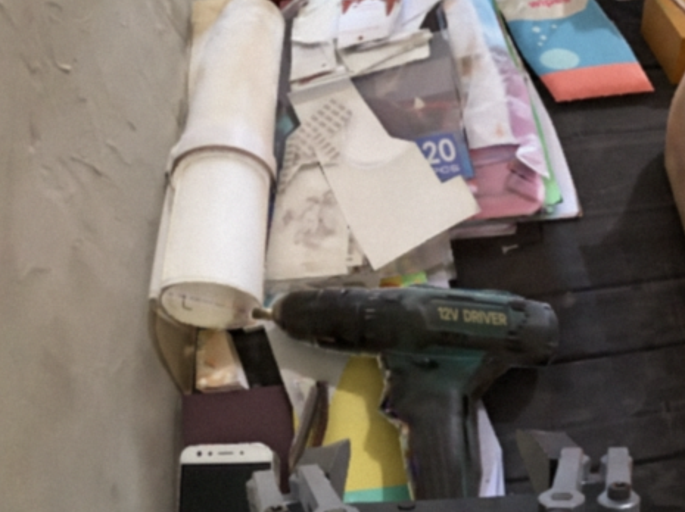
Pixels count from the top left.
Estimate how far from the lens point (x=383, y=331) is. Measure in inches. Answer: around 13.9 in
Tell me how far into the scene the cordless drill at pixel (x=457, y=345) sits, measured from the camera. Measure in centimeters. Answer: around 34.0 cm
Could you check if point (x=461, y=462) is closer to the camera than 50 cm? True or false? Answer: true
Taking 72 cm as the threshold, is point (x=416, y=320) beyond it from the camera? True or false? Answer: false
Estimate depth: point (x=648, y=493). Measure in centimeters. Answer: around 29.9 cm
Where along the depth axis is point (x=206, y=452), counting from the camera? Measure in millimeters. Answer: around 367 mm
